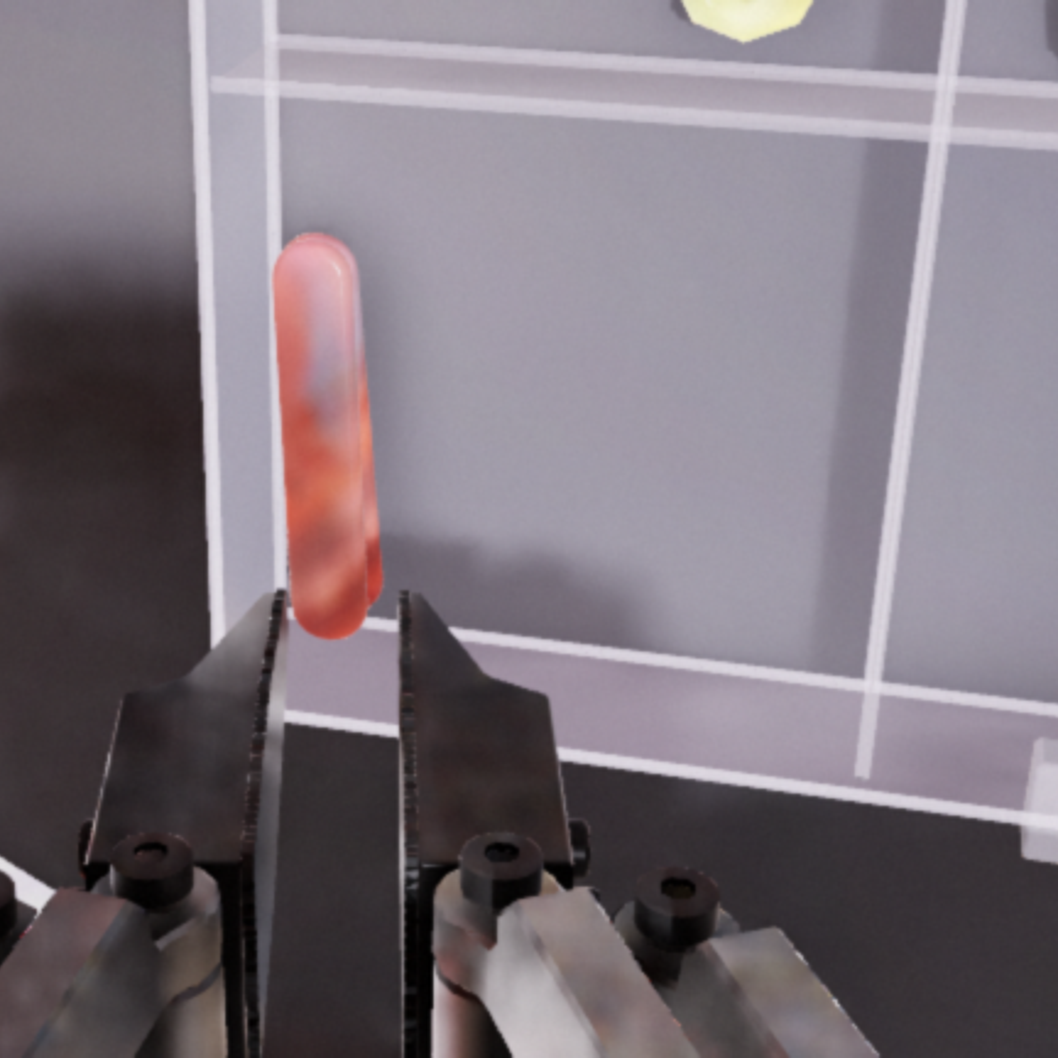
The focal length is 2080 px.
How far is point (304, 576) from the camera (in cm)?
23.0
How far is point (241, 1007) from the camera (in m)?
0.168
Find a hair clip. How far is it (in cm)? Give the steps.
Location: (319, 424)
Endpoints: (315, 232), (339, 638)
Size in pixels = √((339 − 315)² + (638 − 232)²) = 407 px
Real size ≈ 4.5 cm
Depth = focal length × real size ÷ size in pixels = 2080 × 4.5 ÷ 407 = 23.0 cm
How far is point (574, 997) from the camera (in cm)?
13.4
